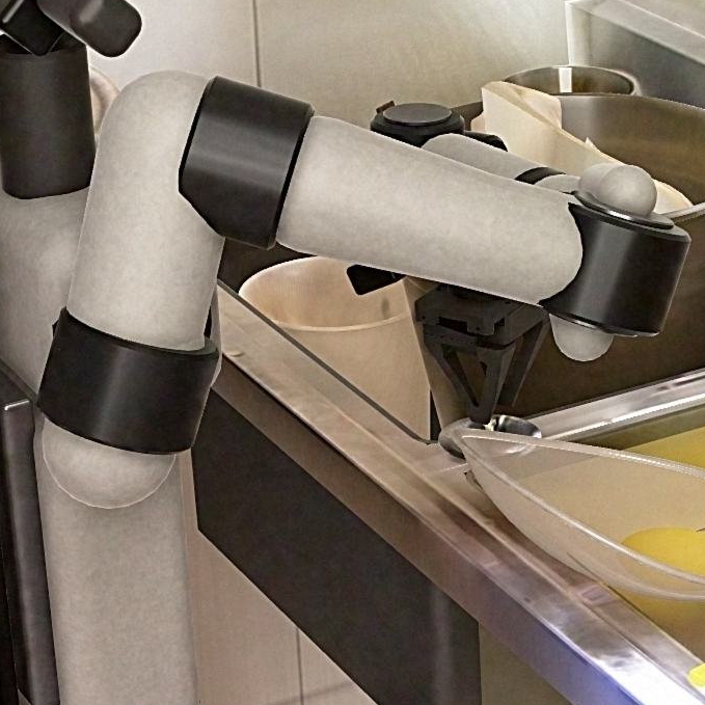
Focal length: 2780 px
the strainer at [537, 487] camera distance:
2.0 meters
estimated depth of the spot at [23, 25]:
1.6 meters
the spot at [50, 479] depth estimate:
1.7 meters
